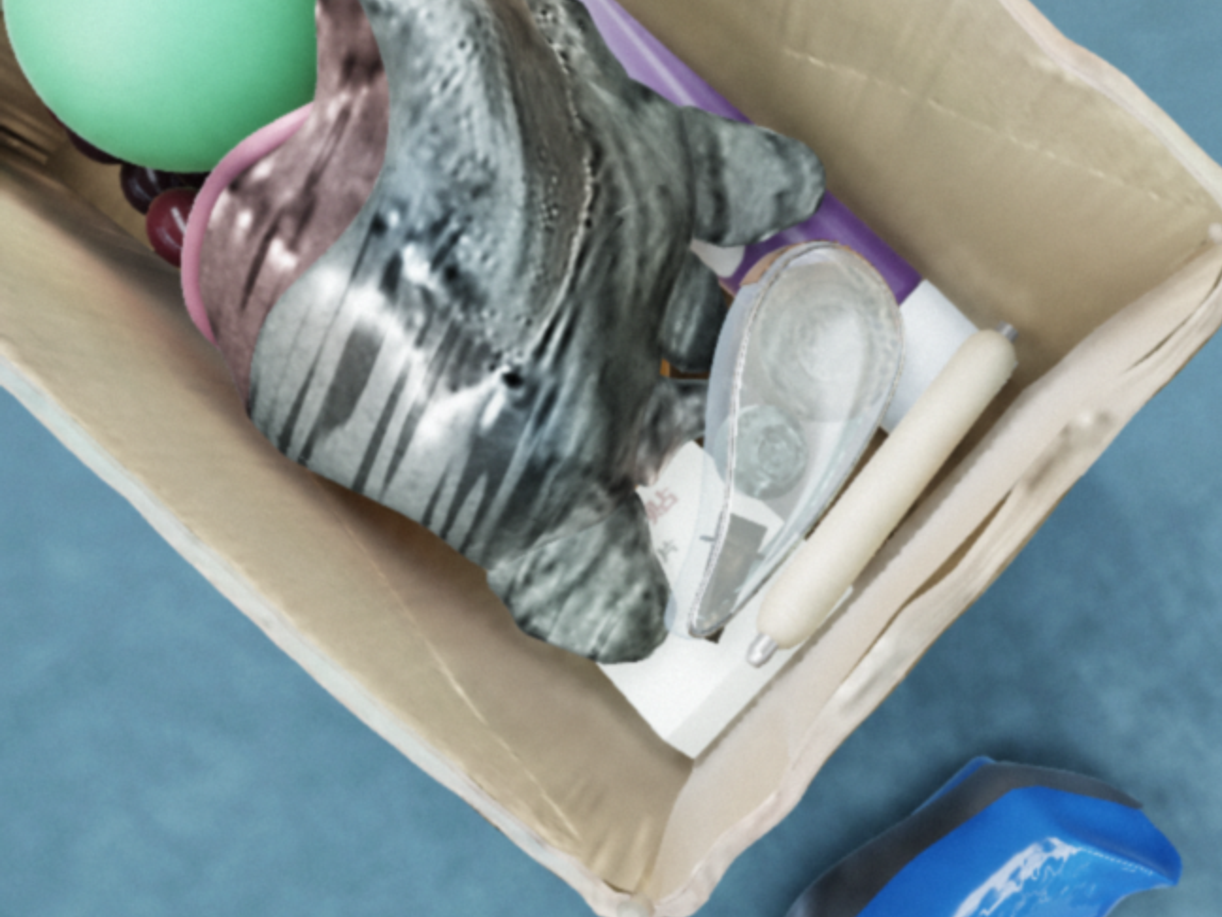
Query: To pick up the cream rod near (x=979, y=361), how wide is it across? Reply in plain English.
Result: About 1.3 centimetres, judging by the image.
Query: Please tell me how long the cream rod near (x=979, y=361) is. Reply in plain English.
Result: I'd put the cream rod near (x=979, y=361) at 9.5 centimetres.
